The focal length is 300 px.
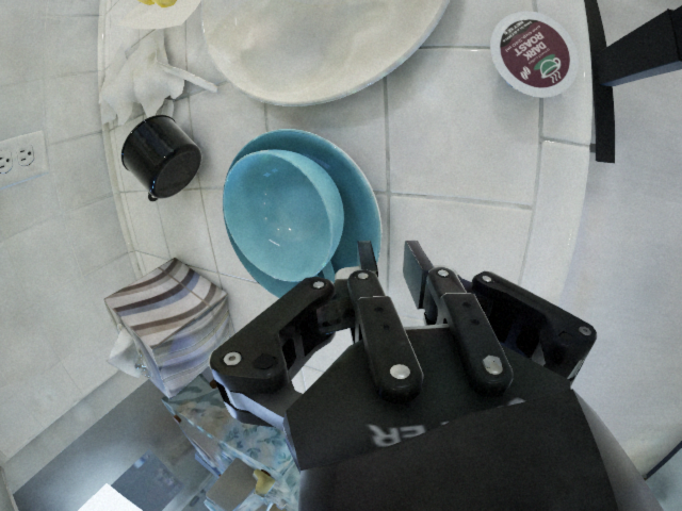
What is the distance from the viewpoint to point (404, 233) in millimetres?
237

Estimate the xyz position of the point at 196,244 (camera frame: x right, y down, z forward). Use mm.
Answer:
(-189, -15, 364)

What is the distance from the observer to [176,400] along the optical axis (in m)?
1.56

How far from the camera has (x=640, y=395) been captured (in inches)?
35.96

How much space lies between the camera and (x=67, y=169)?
32.6cm

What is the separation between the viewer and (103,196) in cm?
40.0

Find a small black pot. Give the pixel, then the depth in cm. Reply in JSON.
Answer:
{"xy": [157, 170], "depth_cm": 24.3}

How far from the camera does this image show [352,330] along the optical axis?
4.89 inches

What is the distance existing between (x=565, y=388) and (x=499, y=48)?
0.16 metres

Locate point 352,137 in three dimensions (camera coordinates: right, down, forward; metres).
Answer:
(0.009, -0.092, 0.223)

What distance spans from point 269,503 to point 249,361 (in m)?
1.57

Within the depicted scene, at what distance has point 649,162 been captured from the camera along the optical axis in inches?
25.33

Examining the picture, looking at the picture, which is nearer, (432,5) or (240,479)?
(432,5)

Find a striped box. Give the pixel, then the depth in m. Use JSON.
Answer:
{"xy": [174, 349], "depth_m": 0.302}

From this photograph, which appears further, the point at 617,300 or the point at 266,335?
the point at 617,300

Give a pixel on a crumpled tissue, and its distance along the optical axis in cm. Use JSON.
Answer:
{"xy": [155, 85], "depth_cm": 26.7}

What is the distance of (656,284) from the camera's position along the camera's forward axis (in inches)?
29.92

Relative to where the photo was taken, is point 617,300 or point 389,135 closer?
point 389,135

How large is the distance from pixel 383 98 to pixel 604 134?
97.4 centimetres

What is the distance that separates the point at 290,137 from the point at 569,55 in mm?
192
